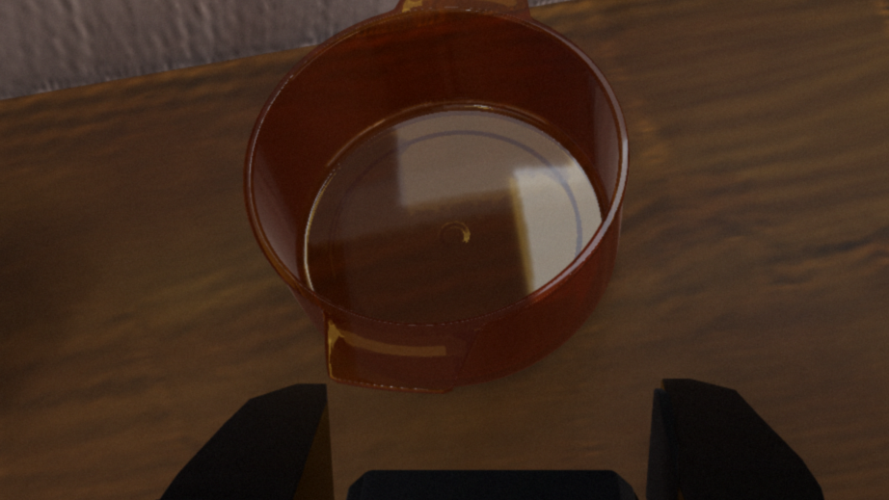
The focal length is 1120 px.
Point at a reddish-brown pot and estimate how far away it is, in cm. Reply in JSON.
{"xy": [487, 209], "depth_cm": 27.9}
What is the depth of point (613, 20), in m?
0.309
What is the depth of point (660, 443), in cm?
16.2
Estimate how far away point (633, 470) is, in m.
0.245
